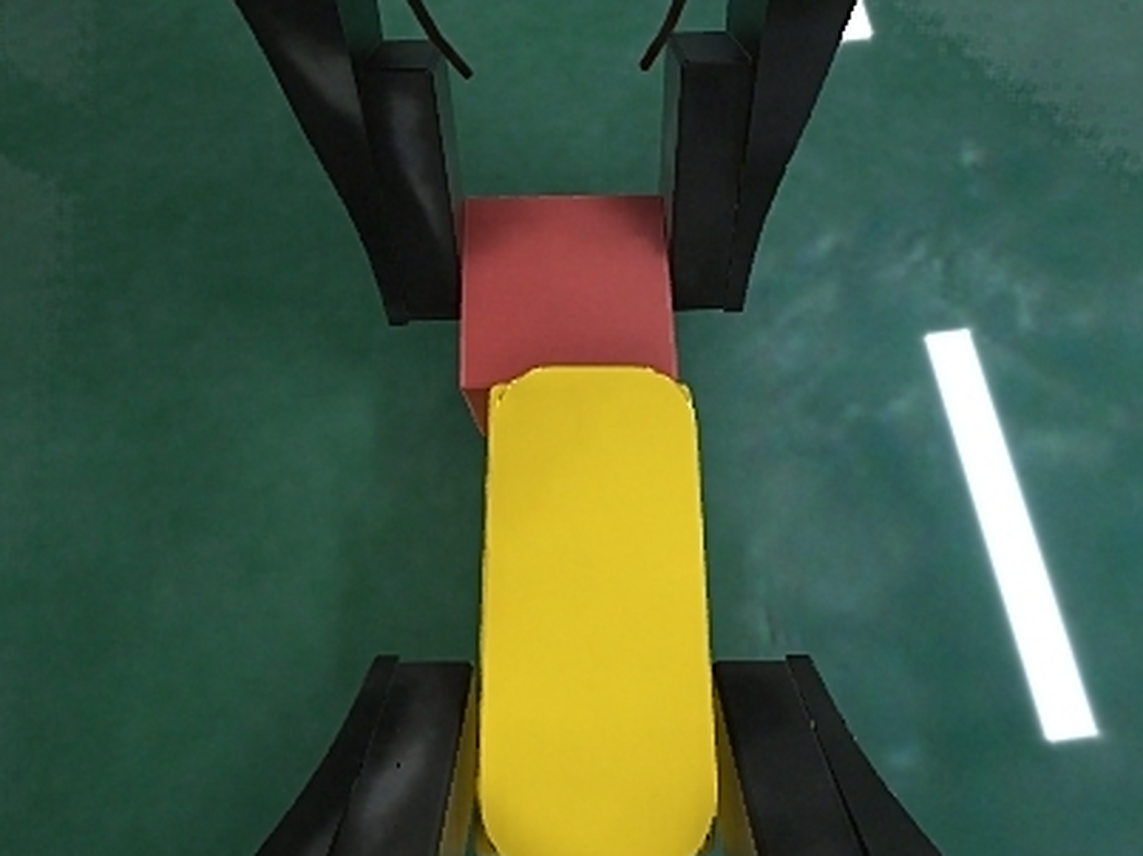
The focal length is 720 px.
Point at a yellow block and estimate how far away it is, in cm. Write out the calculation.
Location: (599, 633)
Edge pixels: (482, 623), (709, 623)
Size in pixels = 709 - 482 = 227 px
True size ~ 2.7 cm
Depth = focal length * true size / size in pixels = 720 * 2.7 / 227 = 8.6 cm
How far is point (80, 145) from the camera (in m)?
0.172
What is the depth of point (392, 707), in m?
0.089
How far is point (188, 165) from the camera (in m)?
0.171
